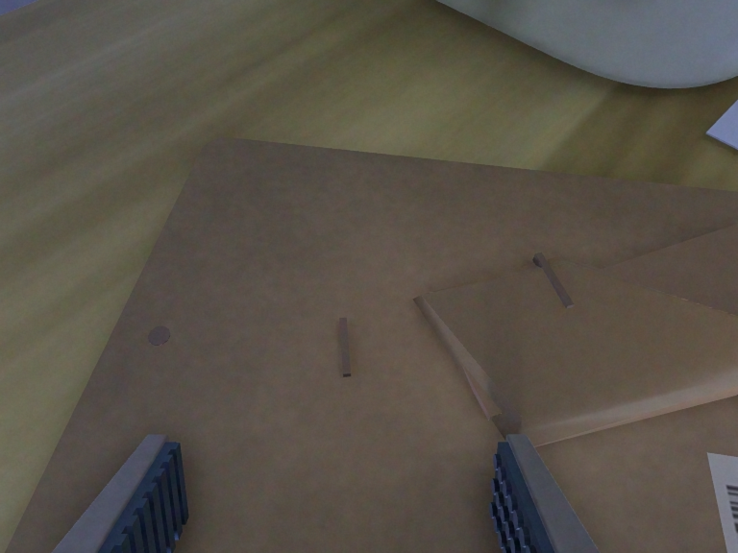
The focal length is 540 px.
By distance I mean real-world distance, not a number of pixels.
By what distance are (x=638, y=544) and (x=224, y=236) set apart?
13.3cm

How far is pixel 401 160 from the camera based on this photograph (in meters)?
0.18

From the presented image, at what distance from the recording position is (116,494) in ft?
0.31

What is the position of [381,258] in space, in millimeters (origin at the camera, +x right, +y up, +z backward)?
(4, 5, -159)

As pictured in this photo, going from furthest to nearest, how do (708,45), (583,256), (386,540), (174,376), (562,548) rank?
1. (708,45)
2. (583,256)
3. (174,376)
4. (386,540)
5. (562,548)

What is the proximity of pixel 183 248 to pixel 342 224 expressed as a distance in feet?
0.16

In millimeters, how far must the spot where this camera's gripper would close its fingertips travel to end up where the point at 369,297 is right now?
46

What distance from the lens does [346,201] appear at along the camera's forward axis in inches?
6.76

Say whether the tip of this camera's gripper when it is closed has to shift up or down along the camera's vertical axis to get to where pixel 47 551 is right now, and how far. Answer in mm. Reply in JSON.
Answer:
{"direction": "down", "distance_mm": 18}

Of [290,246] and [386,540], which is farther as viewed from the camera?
[290,246]

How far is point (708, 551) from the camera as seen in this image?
0.374ft

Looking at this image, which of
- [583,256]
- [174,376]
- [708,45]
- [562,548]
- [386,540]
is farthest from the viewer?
[708,45]

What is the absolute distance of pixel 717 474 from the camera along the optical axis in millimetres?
123

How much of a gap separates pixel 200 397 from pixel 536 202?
0.382ft

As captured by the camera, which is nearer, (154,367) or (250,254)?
(154,367)

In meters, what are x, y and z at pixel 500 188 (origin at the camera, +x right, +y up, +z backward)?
(0.043, 0.029, -0.175)

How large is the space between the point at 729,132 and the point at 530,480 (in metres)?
0.16

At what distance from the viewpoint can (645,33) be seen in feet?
0.60

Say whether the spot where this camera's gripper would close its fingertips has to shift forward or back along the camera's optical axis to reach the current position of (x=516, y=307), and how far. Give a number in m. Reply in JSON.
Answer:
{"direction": "forward", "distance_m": 0.022}

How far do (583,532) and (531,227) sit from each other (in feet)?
0.32

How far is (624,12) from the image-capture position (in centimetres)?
18.2

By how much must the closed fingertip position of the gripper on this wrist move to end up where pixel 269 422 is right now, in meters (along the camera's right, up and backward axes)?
(-0.018, 0.005, -0.008)

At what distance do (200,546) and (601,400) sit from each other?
0.10m

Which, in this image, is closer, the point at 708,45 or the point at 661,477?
the point at 661,477

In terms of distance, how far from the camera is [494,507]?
0.11 m

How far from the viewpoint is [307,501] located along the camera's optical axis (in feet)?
0.39

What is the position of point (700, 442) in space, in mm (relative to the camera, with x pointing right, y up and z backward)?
(79, -39, -127)
